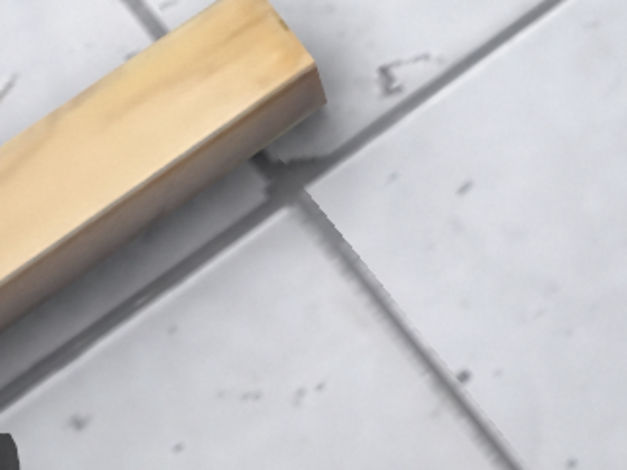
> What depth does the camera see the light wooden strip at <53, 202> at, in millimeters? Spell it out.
three hundred forty-nine millimetres
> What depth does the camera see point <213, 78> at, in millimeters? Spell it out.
three hundred fifty-five millimetres
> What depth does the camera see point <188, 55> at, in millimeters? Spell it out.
three hundred fifty-seven millimetres
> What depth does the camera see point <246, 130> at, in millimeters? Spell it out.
three hundred sixty-two millimetres
